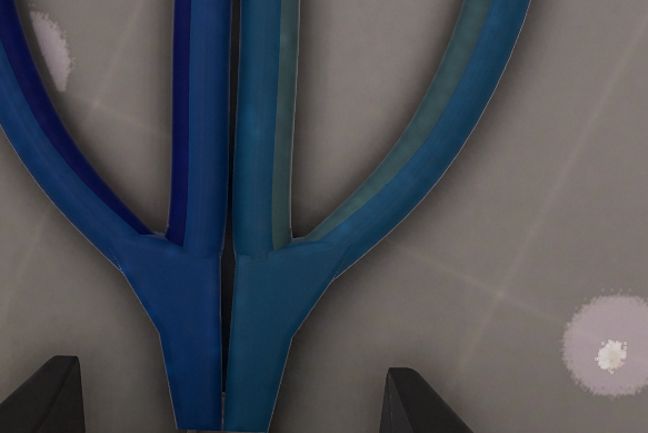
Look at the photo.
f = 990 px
The in-plane displacement between the gripper axis and the scissors located at (190,252) amounts to 5 mm to the left and 16 mm up.
In the wrist camera image, the vertical offset of point (465,416) from the gripper's pointing line is 6 mm down.
The sideways and vertical offset from the gripper's axis to point (371,184) is 16 mm to the right and 23 mm up.
To line the gripper up with point (163,65), it should move 9 mm to the left and 33 mm up.
Aligning the TCP with point (465,416) requires a shift to the right.
The camera's distance to the scissors located at (190,252) comes out to 115 mm.
